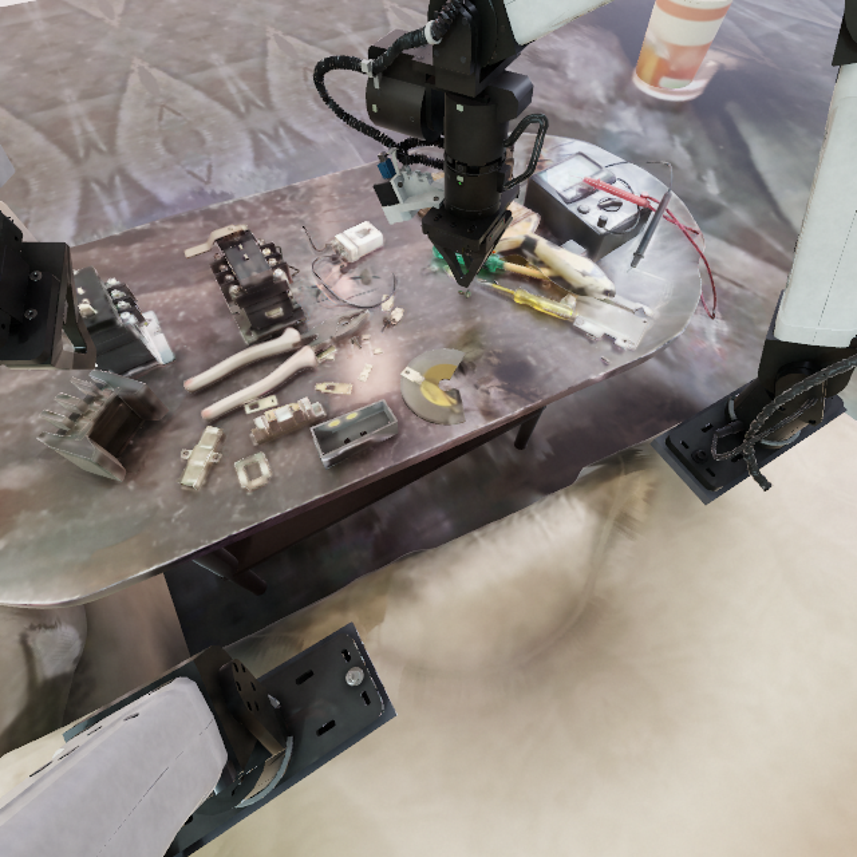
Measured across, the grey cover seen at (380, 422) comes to 41 millimetres.
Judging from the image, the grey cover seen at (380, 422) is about 83 millimetres long.
